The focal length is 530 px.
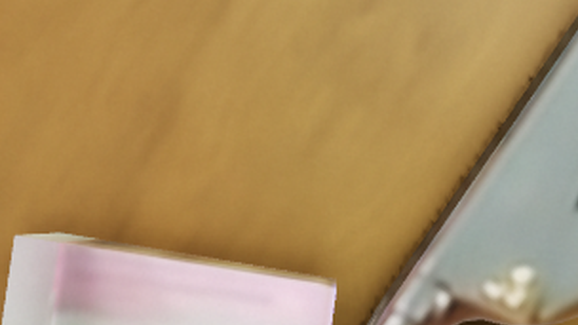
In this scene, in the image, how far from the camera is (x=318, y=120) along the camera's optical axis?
0.435 ft

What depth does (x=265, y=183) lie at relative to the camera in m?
0.13

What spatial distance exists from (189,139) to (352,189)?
0.141 feet

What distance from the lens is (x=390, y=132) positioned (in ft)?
0.43

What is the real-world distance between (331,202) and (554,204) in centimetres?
5.1

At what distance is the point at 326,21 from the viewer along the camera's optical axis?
0.443ft

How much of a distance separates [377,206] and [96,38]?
84mm

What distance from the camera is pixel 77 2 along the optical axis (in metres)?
0.14

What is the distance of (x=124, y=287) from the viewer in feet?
0.37

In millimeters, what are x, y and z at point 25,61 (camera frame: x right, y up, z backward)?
(-68, 26, -141)

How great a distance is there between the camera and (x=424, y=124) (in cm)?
13.0

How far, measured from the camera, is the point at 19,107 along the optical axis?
14.0 cm

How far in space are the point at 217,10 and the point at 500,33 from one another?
0.07 metres

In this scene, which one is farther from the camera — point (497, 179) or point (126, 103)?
point (126, 103)

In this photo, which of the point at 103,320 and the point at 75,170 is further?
the point at 75,170

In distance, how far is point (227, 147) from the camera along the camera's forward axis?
134 mm

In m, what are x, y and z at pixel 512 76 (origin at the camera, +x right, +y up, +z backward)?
(0.055, 0.021, -0.129)

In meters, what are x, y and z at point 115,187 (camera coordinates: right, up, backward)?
(-0.044, -0.006, -0.136)

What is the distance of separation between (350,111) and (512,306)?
0.195 feet

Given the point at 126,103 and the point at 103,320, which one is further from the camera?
the point at 126,103
